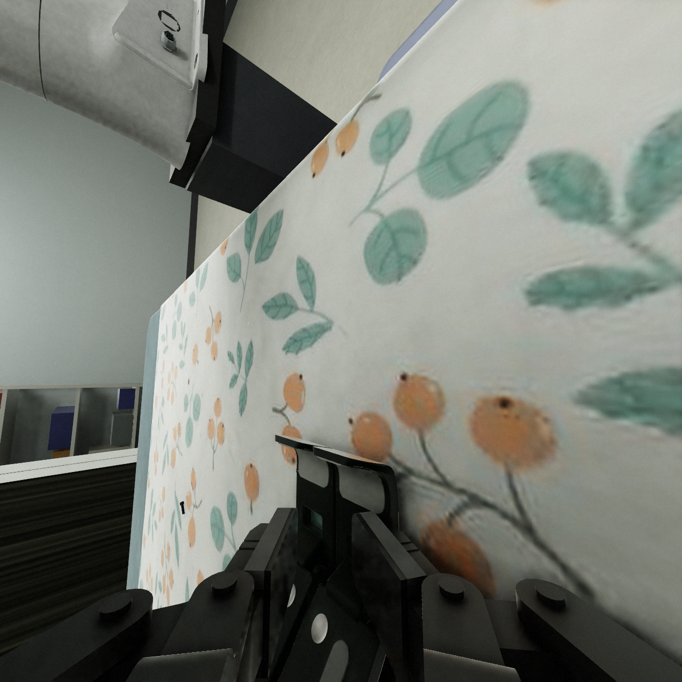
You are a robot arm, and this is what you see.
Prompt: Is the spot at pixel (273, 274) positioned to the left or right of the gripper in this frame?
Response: left

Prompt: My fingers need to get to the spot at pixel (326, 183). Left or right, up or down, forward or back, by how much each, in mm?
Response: 3 to the left, then 158 up, then 36 forward

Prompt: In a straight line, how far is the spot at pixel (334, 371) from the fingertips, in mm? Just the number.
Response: 67

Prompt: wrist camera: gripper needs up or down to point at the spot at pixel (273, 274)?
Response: up

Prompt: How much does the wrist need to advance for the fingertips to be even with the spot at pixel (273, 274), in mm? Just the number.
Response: 82

